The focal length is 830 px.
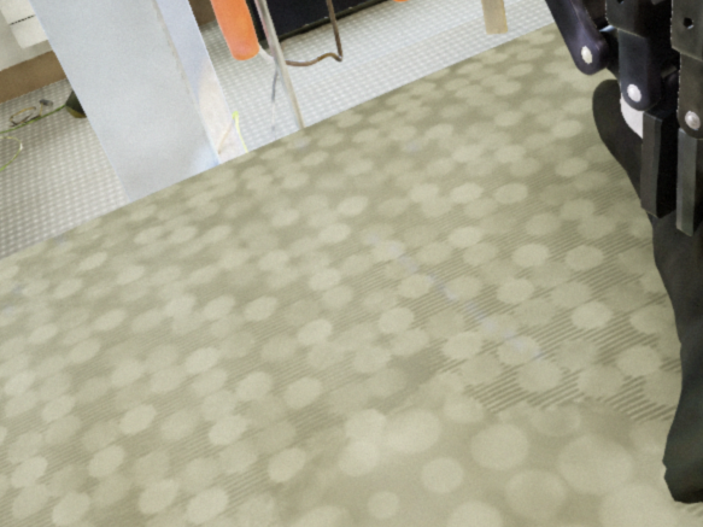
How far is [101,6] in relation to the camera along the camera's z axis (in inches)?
23.72

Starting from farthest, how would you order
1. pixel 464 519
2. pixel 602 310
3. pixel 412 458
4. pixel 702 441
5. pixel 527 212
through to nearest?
pixel 527 212, pixel 602 310, pixel 412 458, pixel 464 519, pixel 702 441

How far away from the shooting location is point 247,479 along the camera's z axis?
0.917 ft

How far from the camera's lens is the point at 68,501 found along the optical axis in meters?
0.292

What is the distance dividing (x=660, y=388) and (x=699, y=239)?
0.174 feet

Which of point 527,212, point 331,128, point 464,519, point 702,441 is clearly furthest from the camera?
point 331,128

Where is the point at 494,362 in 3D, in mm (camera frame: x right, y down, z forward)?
(51, 35, 294)

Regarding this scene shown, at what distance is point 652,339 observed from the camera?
285 millimetres

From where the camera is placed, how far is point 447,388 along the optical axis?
289 mm

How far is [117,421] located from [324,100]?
67.66 inches

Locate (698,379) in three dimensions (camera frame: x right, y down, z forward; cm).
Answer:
(8.9, 3.0, 21.4)

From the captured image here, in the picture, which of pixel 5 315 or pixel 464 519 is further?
pixel 5 315

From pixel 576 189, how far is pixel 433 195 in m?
0.063

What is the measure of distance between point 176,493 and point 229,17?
1.353ft

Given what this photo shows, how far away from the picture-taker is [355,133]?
1.454ft

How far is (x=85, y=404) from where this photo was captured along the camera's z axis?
0.328 meters

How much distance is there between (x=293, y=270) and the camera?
1.185 feet

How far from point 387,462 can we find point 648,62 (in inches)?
5.70

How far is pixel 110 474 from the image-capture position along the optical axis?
0.297m

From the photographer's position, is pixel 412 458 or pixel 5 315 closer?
pixel 412 458

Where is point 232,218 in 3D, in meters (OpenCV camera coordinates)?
(-0.059, -0.022, 0.407)

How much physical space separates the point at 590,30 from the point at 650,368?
111 mm
